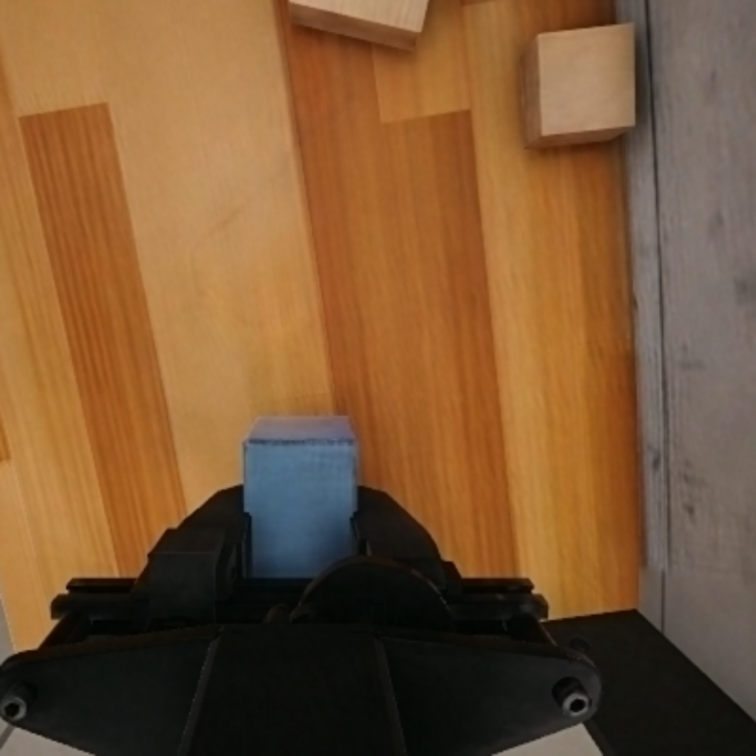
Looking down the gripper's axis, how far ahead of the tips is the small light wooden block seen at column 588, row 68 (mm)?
24
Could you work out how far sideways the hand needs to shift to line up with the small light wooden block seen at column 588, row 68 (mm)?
87 right
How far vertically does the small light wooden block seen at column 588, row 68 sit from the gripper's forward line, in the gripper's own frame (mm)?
135 up
